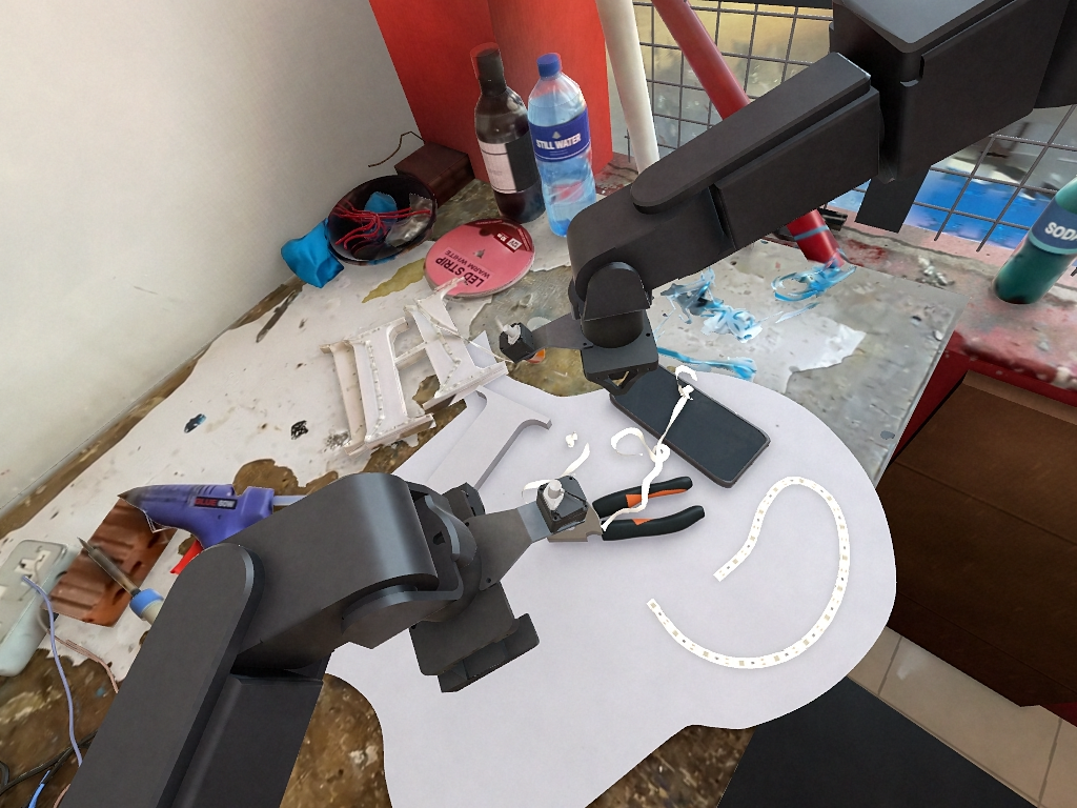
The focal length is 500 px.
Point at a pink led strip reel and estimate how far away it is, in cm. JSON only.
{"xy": [508, 247], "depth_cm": 78.8}
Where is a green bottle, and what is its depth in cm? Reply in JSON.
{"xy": [1031, 263], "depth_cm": 61.0}
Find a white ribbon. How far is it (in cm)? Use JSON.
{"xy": [658, 463], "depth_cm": 53.4}
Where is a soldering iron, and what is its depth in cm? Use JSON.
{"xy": [147, 600], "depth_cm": 54.0}
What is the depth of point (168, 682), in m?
0.205
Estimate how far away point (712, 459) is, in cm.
52.9
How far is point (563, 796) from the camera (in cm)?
40.5
